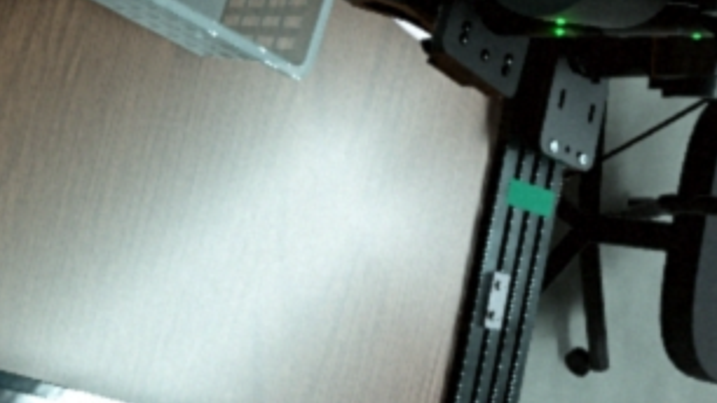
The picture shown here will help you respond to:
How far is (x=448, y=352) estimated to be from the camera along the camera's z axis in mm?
825

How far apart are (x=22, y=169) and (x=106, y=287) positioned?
0.088 m

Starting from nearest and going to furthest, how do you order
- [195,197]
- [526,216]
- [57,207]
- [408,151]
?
[57,207], [195,197], [408,151], [526,216]

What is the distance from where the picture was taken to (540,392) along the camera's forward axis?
7.004 ft

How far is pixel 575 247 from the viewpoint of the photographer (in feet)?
6.440

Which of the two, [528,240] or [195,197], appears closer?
[195,197]

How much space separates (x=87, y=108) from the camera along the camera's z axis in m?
0.599

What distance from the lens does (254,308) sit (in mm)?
692

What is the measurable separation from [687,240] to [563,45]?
0.845 metres

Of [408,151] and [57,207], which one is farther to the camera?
[408,151]

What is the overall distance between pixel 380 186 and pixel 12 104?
286 mm

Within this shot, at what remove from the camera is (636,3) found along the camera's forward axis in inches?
15.91

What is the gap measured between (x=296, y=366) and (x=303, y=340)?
1.8cm

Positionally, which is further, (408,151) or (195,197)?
(408,151)

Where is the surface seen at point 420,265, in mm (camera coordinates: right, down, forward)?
(46, 48, 796)

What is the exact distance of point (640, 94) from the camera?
228.9 cm

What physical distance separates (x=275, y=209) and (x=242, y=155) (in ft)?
0.149

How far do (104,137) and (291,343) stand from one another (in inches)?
7.92

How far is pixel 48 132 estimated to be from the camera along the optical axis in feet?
1.911

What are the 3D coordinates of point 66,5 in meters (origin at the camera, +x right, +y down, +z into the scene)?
(-0.164, -0.110, 0.585)

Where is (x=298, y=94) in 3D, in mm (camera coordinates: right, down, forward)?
(-40, -71, 704)

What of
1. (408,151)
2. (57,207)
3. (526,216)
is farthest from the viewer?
(526,216)

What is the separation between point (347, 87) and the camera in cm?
73.4
